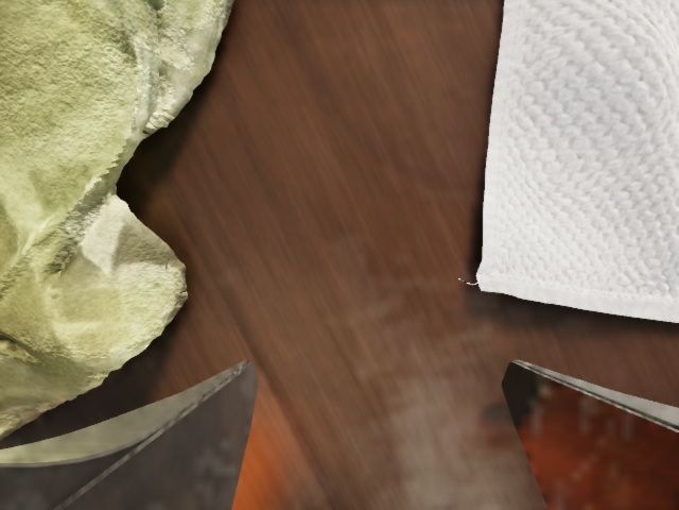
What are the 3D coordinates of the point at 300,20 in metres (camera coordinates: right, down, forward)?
(-0.016, -0.099, 0.185)

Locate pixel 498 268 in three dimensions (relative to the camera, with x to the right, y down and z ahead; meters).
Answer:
(0.068, 0.006, 0.186)

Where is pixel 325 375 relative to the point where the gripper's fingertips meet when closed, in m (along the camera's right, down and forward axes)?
(-0.019, 0.025, 0.086)

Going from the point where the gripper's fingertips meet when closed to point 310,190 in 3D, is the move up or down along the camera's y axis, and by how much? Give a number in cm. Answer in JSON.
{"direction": "up", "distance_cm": 6.3}

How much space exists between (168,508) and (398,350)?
149 millimetres

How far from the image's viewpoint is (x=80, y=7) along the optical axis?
0.541 ft

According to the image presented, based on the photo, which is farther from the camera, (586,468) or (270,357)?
(270,357)

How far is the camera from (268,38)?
0.617 feet

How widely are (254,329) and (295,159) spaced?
84 millimetres

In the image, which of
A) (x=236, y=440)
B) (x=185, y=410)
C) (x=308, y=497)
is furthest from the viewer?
(x=308, y=497)

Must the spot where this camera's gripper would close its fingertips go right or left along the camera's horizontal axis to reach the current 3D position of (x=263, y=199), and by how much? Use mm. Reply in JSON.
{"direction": "left", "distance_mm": 47}

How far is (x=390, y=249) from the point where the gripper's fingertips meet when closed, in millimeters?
80

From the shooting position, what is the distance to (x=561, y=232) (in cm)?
18.3

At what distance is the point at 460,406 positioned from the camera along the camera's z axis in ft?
0.683

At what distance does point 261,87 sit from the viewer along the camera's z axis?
192mm

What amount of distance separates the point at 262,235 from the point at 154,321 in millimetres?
63

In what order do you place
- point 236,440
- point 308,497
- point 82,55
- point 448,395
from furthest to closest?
point 308,497 > point 448,395 > point 82,55 > point 236,440

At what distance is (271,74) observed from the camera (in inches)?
7.51

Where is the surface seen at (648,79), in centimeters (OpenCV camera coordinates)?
(11.0, -6.3, 15.6)

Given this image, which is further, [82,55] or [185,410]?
[82,55]

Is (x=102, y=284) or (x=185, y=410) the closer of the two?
(x=185, y=410)

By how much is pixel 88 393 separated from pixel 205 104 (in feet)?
0.537

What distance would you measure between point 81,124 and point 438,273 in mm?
162

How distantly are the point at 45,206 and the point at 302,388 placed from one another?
0.140 m

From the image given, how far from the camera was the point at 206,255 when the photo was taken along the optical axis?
210mm

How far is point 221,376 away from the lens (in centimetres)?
10.2

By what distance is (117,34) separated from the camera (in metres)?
0.169
